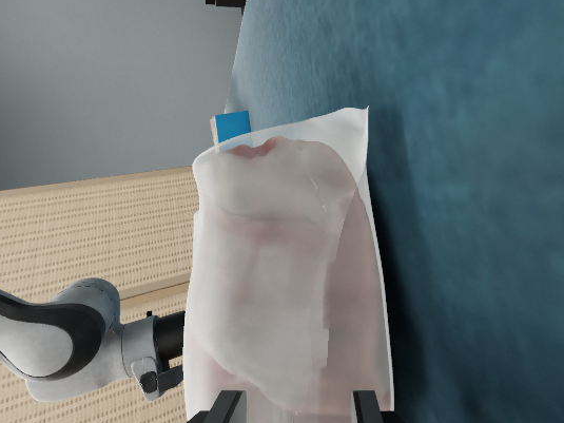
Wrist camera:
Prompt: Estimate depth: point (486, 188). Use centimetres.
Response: 6.8 centimetres

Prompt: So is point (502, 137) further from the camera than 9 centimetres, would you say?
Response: nope

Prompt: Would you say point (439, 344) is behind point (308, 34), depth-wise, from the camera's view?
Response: nope

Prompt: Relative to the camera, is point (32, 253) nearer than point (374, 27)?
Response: nope

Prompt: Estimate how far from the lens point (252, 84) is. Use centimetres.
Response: 34.4 centimetres

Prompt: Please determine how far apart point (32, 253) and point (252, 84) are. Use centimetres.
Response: 126.0 centimetres

